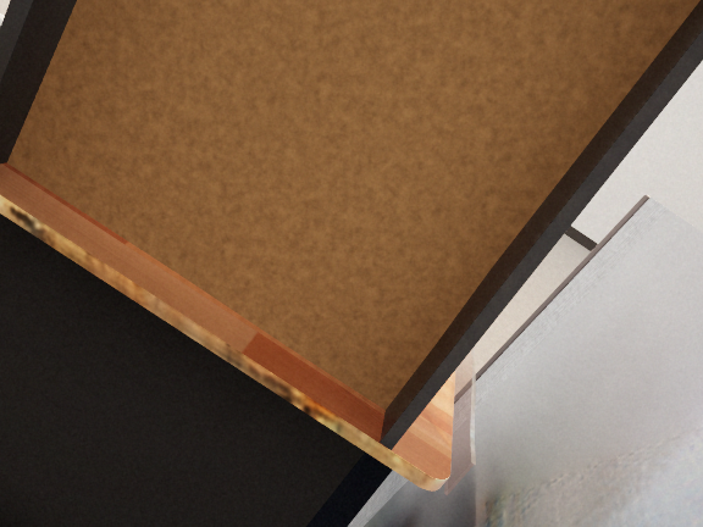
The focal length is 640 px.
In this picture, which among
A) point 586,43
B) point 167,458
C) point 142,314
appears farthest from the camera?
point 167,458

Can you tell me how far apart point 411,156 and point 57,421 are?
319 millimetres

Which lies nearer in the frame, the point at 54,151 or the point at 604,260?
the point at 54,151

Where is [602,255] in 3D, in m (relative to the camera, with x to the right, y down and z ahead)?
(0.288, -0.009, 0.735)

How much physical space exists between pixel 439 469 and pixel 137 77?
13.00 inches

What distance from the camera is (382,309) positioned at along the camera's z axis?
1.447ft

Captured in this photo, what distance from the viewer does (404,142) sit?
40.6cm

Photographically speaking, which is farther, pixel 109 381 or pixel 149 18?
pixel 109 381

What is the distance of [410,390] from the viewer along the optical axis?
1.412 feet

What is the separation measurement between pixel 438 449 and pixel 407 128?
0.227 metres

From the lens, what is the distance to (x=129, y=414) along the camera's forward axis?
1.517 feet

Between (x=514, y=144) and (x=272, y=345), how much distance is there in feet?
0.691

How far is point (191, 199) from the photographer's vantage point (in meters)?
0.442

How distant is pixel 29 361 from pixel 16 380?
0.80 inches

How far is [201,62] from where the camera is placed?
0.414 meters

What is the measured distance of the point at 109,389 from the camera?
1.507 feet

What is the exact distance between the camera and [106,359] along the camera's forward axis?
45.2cm

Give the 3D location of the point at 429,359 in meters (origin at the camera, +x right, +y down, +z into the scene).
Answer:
(0.053, 0.065, 0.436)

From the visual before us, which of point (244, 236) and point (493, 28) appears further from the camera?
point (244, 236)

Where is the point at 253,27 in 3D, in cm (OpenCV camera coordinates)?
(-6.1, -14.7, 40.2)

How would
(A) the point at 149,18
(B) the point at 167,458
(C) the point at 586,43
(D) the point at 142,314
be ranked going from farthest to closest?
1. (B) the point at 167,458
2. (D) the point at 142,314
3. (A) the point at 149,18
4. (C) the point at 586,43

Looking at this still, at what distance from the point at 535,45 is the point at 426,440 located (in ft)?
0.898

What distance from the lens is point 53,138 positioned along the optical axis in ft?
1.459
